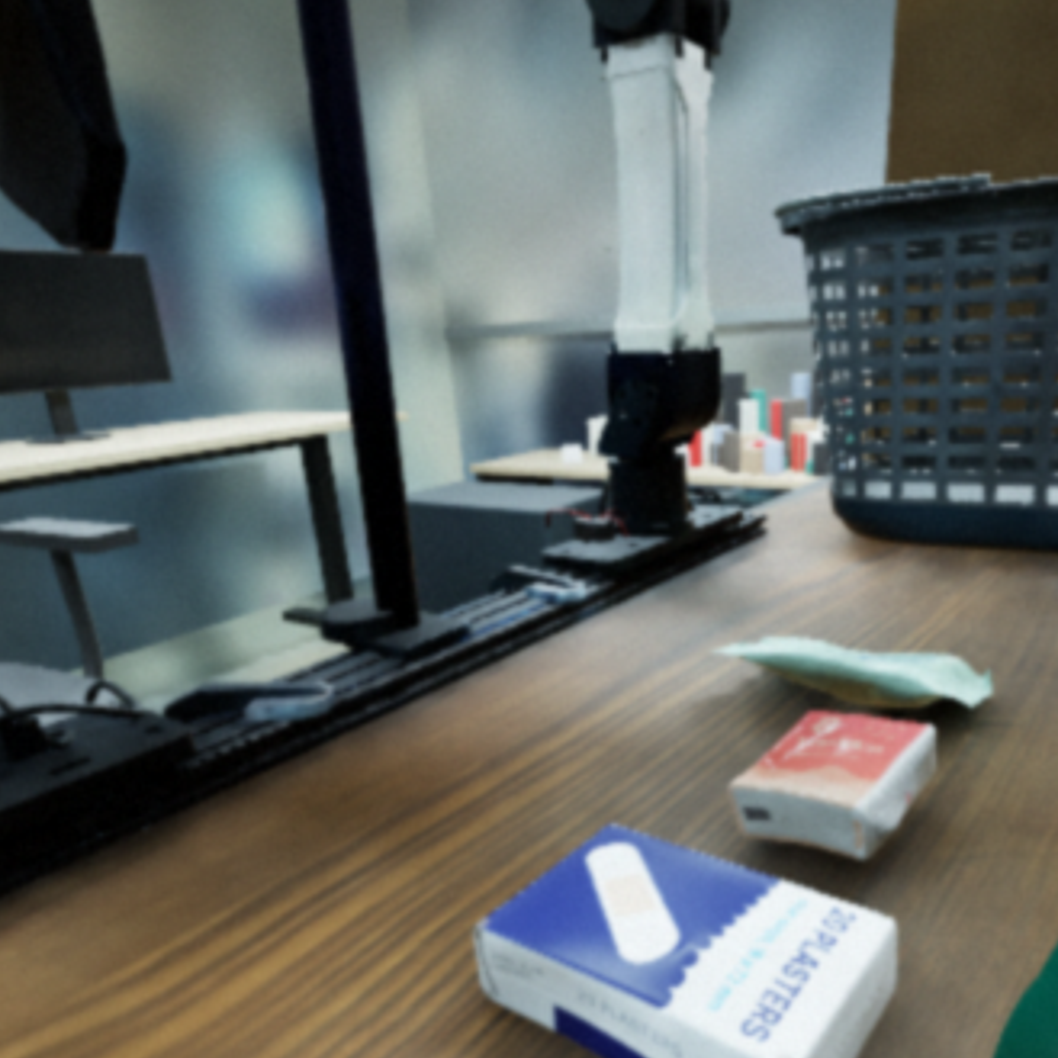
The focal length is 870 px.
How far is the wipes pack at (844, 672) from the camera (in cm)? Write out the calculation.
Real size: about 12.1 cm
Edge pixels: (749, 661), (990, 689)
Apparent size = sqrt((990 - 749)^2 + (689 - 661)^2) = 243 px
Distance from the camera = focal length * real size / apparent size = 870 * 12.1 / 243 = 43.3 cm
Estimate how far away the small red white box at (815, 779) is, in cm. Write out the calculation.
Real size: about 6.2 cm
Edge pixels: (749, 770), (916, 794)
Apparent size = sqrt((916 - 749)^2 + (794 - 770)^2) = 169 px
Distance from the camera = focal length * real size / apparent size = 870 * 6.2 / 169 = 31.9 cm
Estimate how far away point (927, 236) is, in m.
0.631
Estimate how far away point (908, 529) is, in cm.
72.2
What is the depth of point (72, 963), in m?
0.288
